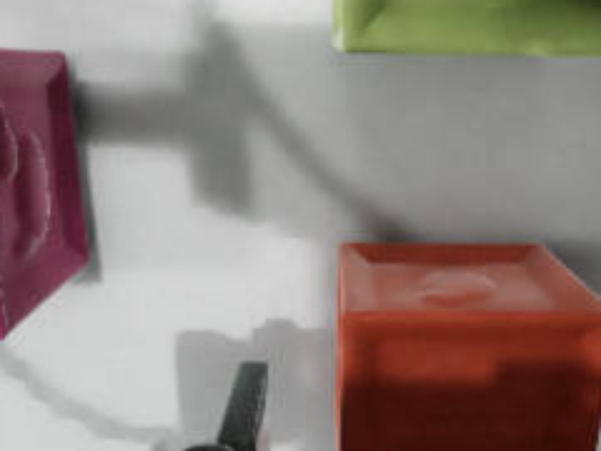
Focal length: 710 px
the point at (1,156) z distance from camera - 14.4 centimetres
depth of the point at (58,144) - 17.6 centimetres
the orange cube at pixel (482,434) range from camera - 14.1 centimetres
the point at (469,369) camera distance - 14.0 centimetres
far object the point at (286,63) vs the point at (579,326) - the point at (286,63)
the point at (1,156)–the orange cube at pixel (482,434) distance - 11.0 centimetres
